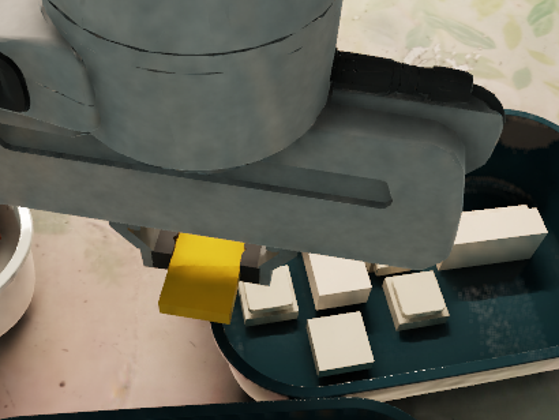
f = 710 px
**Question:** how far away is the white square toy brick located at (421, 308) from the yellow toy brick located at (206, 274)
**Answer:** approximately 154 millimetres

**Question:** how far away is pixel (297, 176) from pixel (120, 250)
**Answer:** approximately 223 millimetres

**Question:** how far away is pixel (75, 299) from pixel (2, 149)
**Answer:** approximately 179 millimetres

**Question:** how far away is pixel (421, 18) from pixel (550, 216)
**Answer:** approximately 215 millimetres

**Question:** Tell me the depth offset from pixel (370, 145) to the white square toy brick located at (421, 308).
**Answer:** approximately 184 millimetres

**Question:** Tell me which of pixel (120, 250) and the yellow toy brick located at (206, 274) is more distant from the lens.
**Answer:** pixel (120, 250)

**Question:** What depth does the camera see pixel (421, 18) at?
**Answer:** approximately 588 millimetres

